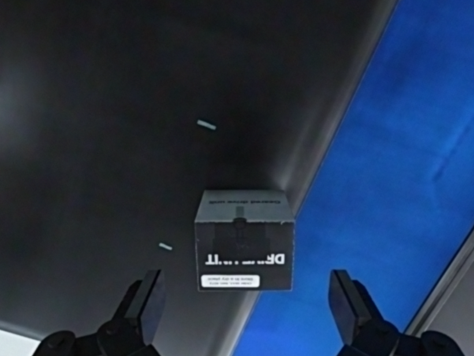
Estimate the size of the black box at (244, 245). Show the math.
True size: about 6.8 cm
Opposite edges: (244, 190), (245, 291)
Size in the image = sqrt((245 - 244)^2 + (291 - 190)^2) = 101 px
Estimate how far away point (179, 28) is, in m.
0.20
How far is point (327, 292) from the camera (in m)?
0.35
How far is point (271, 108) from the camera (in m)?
0.21
